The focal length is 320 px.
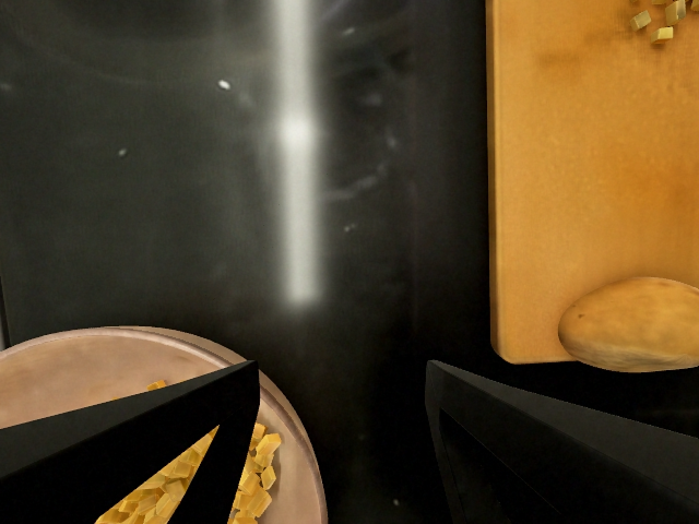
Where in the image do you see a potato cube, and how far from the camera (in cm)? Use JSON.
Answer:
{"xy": [173, 486], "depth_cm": 15.2}

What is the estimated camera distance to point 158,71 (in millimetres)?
166

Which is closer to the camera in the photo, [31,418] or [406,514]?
[31,418]

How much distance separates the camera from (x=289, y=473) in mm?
170

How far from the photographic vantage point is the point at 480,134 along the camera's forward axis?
0.17 m

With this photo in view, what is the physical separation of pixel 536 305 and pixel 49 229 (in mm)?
264

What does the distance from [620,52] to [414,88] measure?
98 mm

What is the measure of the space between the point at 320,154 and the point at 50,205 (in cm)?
14.8

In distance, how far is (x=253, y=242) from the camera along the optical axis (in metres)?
0.17

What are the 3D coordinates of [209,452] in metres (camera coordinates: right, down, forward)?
(-0.033, 0.045, 0.076)

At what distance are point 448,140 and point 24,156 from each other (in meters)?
0.22

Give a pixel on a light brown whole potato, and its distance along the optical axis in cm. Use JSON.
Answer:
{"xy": [637, 317], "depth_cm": 14.3}

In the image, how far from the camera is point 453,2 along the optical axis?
0.16m

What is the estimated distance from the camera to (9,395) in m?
0.14

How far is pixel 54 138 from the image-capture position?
16.9 centimetres

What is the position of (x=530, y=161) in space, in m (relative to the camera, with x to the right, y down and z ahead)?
(0.090, -0.050, 0.160)

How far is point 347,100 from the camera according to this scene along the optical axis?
0.17m
